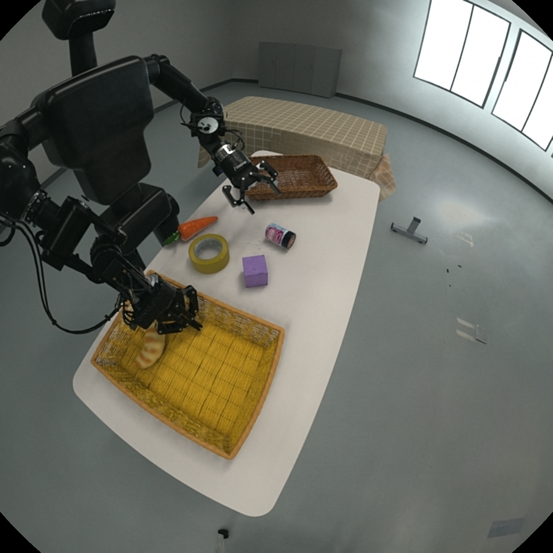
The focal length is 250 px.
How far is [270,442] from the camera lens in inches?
17.36

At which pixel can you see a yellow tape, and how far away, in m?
(221, 262), 0.657 m

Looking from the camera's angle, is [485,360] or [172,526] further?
[485,360]

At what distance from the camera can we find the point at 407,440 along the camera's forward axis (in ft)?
3.33

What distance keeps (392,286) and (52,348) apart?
2402mm

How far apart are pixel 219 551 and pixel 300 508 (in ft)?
1.48

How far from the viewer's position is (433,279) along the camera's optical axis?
1624 millimetres

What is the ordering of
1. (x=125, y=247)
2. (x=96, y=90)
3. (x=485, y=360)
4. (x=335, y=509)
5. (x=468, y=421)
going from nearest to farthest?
(x=96, y=90) → (x=125, y=247) → (x=335, y=509) → (x=468, y=421) → (x=485, y=360)

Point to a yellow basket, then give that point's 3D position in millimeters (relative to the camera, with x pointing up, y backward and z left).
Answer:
(195, 379), at (-230, -506, 181)

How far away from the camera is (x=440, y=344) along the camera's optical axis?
1.33 meters

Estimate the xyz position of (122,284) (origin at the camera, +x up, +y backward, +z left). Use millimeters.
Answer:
(-13, -356, 252)

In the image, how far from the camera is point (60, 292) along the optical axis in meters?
1.42

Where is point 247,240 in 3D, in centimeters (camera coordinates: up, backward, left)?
(10.9, -74.7, 8.7)

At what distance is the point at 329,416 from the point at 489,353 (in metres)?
1.28

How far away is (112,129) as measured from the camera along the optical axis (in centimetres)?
46.0

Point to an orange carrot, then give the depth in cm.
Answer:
[192, 227], 71.7 cm

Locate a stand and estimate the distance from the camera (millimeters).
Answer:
(414, 222), 1718 millimeters

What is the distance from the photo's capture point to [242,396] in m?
0.49

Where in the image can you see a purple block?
[255,266]

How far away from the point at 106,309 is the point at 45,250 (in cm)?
138.3

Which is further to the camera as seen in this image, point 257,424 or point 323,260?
point 323,260

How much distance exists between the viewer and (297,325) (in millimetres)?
598
